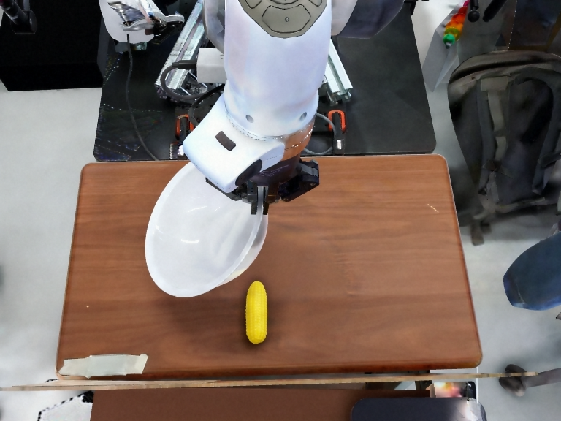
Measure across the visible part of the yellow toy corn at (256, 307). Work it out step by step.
True span ≈ 8.8 cm
Edge pixels: (256, 281), (256, 343)
Span in pixels = 343 − 281 = 62 px
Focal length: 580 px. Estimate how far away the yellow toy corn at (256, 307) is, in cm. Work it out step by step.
Depth = focal length × true span / span in pixels = 580 × 8.8 / 62 = 82.3 cm
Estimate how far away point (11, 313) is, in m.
1.626
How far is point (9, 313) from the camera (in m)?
1.626
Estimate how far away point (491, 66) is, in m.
1.518
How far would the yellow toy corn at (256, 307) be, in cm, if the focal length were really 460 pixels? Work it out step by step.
Depth = focal length × true span / span in pixels = 460 × 8.8 / 62 = 65.3 cm
